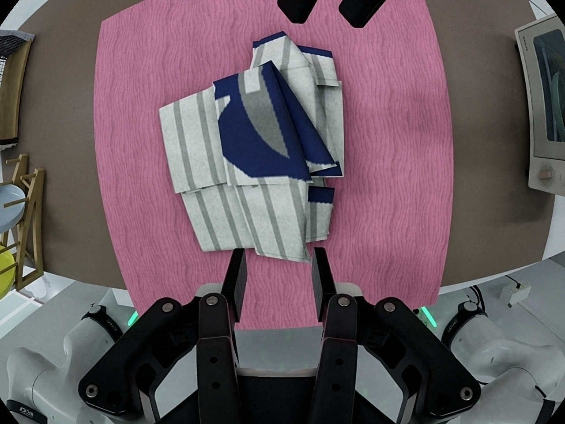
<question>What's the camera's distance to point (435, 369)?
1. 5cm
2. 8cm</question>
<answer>1</answer>
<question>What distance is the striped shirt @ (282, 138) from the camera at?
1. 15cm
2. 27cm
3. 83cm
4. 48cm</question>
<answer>1</answer>
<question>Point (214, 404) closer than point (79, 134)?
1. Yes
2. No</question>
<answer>1</answer>
